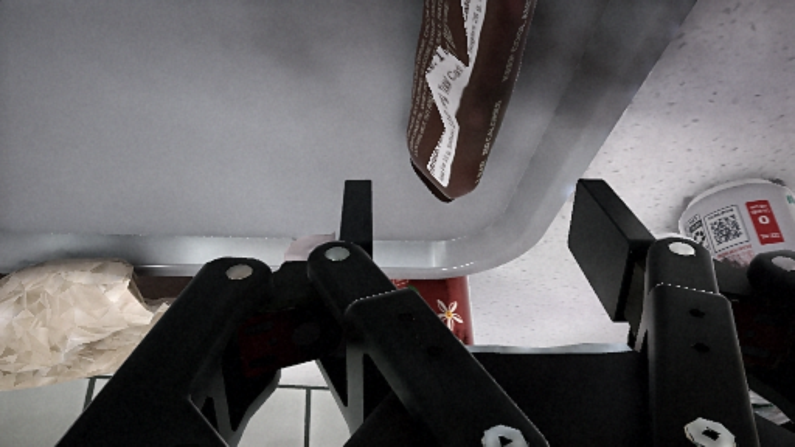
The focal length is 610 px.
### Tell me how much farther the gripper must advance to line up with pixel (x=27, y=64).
About 3.2 in

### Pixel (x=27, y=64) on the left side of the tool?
Yes

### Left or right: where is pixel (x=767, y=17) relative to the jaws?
Right

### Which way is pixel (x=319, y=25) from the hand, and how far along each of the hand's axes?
Left: 1.7 in, up: 1.5 in, forward: 2.8 in

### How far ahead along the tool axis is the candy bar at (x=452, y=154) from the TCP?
About 2.5 in

